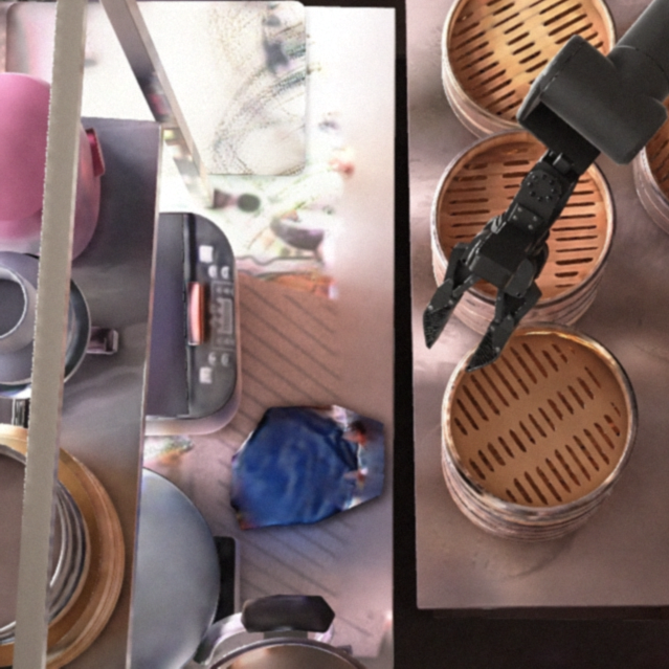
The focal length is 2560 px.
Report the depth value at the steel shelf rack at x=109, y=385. Looking through the camera, the steel shelf rack at x=109, y=385 is about 284 centimeters away.
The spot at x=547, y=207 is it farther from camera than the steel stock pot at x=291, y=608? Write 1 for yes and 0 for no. 0
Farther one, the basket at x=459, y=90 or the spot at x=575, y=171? Measured from the camera, the farther of the basket at x=459, y=90 and the spot at x=575, y=171 is the basket at x=459, y=90.
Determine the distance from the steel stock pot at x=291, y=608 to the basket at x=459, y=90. Taking depth into account, the steel stock pot at x=291, y=608 and the basket at x=459, y=90 are 65 centimeters apart.
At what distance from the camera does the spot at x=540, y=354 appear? The scene depth at the spot at x=540, y=354 is 280 centimeters.
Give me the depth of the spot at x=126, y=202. The image puts the spot at x=126, y=202 at a depth of 287 centimeters.
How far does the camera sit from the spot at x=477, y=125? The distance from the camera to the spot at x=477, y=125 is 313 centimeters.
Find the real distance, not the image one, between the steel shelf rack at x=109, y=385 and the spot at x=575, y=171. Measured in 3D, the distance from the steel shelf rack at x=109, y=385 to the spot at x=575, y=171 is 60 centimeters.
